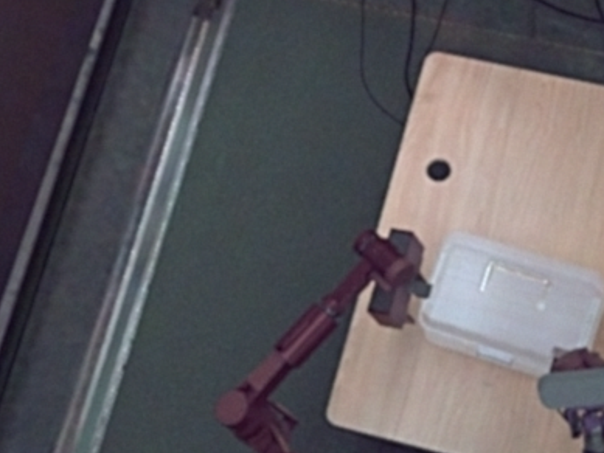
Q: Can you tell how far the clear plastic organizer box at <530, 320> is from the camera?
A: 3.05 meters
Q: What's the as-the-crow-flies distance from the spot at <241, 323> to the clear plastic organizer box at <530, 320>?
A: 1.03 meters
Q: Say the depth of the spot at <250, 298>.
A: 3.93 meters
Q: What is the distance between the camera and the spot at <59, 258>?
A: 4.01 meters
Q: Say the depth of the spot at <533, 36>.
A: 4.08 meters
Q: What is the distance between the camera and the spot at <163, 452>?
A: 3.84 meters
